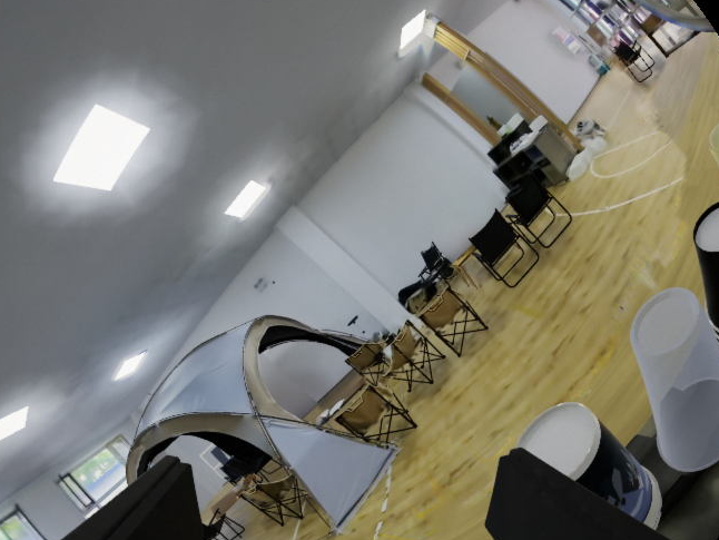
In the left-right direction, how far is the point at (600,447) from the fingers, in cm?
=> 14.6 cm to the right
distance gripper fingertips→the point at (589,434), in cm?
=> ~16.1 cm
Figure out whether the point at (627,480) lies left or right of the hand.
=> right
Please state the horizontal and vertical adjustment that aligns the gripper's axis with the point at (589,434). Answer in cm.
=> 14.4 cm to the right, then 3.1 cm down
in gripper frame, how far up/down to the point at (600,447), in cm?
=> 3.5 cm down
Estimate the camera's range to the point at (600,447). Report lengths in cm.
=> ~11.4 cm
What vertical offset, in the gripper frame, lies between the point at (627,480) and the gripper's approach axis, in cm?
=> 6.6 cm down
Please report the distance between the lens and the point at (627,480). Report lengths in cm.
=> ~10.8 cm
